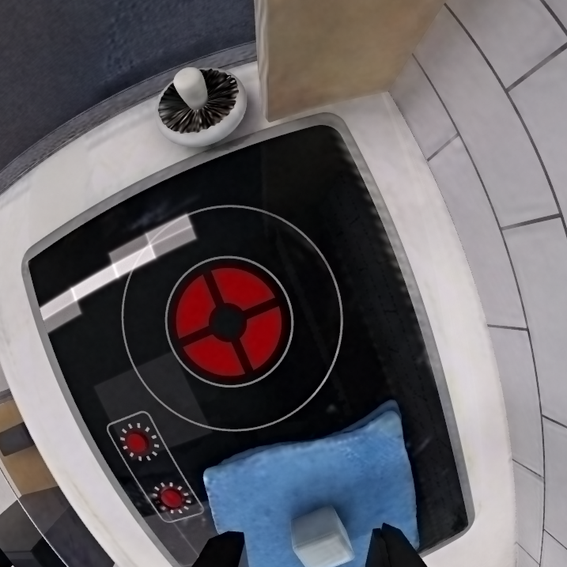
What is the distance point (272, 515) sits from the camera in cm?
13.6

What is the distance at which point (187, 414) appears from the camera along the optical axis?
0.14 metres

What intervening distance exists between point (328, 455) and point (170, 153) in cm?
17.0

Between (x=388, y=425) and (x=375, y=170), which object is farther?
(x=375, y=170)

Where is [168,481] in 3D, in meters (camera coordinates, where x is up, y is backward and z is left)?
(-0.103, -0.142, 0.063)

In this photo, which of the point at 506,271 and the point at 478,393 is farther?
the point at 478,393

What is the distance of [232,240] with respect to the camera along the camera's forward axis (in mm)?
149

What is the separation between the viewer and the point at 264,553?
0.439 ft

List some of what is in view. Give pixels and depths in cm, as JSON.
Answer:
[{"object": "block", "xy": [313, 536], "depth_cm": 11.5}, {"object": "white mushroom", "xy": [209, 111], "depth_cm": 13.7}]

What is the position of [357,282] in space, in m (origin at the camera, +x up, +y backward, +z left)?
(0.001, -0.150, -0.035)

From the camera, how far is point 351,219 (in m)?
0.15

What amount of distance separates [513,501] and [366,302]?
193 millimetres

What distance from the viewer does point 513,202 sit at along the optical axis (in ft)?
0.35

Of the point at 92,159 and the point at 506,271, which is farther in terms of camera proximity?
the point at 92,159

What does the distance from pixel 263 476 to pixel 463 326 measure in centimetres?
13.1

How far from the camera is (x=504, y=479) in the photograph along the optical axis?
0.15 metres

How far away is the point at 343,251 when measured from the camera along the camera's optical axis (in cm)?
15.1

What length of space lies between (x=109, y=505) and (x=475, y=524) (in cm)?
24.5
